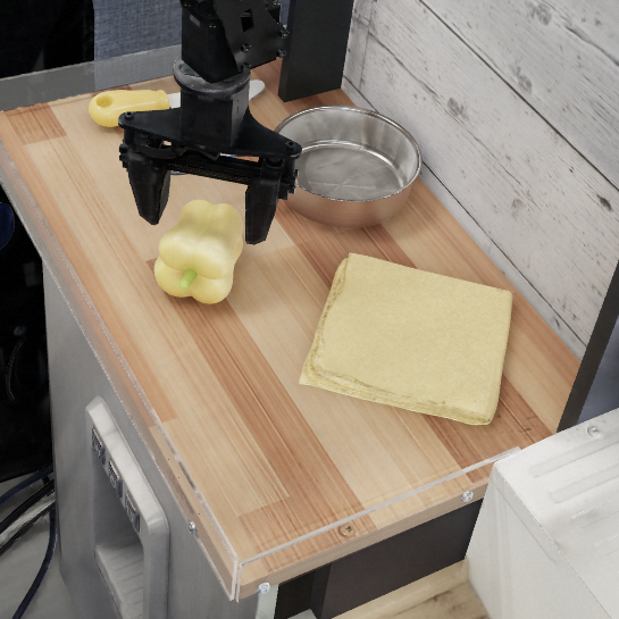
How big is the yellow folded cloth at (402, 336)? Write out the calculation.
Real size: about 10.9 cm
Edge pixels: (320, 316), (504, 362)
Apparent size = sqrt((504 - 320)^2 + (362 - 316)^2) = 190 px
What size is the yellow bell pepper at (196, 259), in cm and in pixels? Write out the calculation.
Real size: about 5.8 cm
Edge pixels: (188, 296), (210, 203)
Apparent size = sqrt((210 - 188)^2 + (296 - 203)^2) = 96 px
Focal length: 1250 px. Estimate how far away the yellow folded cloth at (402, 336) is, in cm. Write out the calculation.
Distance = focal length * real size / apparent size = 1250 * 10.9 / 190 = 71.7 cm
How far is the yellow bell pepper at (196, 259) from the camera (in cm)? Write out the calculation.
Distance = focal length * real size / apparent size = 1250 * 5.8 / 96 = 75.5 cm
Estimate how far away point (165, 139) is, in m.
0.68
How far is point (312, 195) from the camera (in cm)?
77.5
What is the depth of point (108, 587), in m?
0.91
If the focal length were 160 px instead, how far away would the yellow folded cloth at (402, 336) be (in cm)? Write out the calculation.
Distance = focal length * real size / apparent size = 160 * 10.9 / 190 = 9.2 cm
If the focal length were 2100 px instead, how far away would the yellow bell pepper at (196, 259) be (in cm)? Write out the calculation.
Distance = focal length * real size / apparent size = 2100 * 5.8 / 96 = 126.9 cm
